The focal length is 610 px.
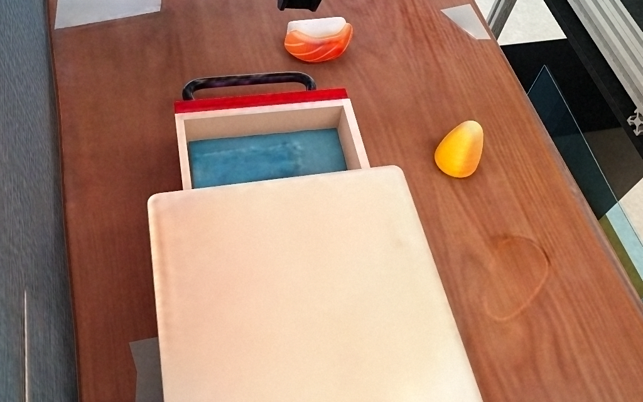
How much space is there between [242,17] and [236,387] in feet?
1.186

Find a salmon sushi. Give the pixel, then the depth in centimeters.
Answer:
(328, 35), 49.7 centimeters

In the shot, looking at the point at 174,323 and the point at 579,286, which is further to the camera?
the point at 579,286

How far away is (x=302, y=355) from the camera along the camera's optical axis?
28.7 cm

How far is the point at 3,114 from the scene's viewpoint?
1.104 ft

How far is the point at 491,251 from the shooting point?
1.456 ft

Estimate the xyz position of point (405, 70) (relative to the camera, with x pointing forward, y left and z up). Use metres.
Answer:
(0.528, -0.074, 0.114)

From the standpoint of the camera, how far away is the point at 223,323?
291 millimetres

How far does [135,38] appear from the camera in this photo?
0.511 metres

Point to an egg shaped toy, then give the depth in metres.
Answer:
[458, 149], 0.453 metres

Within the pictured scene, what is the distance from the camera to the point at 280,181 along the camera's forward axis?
0.337 metres

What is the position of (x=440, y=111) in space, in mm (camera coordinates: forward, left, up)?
(509, -100, 75)

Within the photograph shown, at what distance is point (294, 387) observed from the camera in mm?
279

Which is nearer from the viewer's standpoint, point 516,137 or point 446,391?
point 446,391

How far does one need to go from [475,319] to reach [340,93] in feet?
0.584

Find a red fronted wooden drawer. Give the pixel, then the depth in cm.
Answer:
(237, 123), 38.2 cm

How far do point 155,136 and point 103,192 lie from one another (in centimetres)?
6.0

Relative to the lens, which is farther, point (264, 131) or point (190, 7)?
point (190, 7)

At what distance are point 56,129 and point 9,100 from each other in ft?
0.465

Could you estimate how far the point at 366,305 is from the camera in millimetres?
304
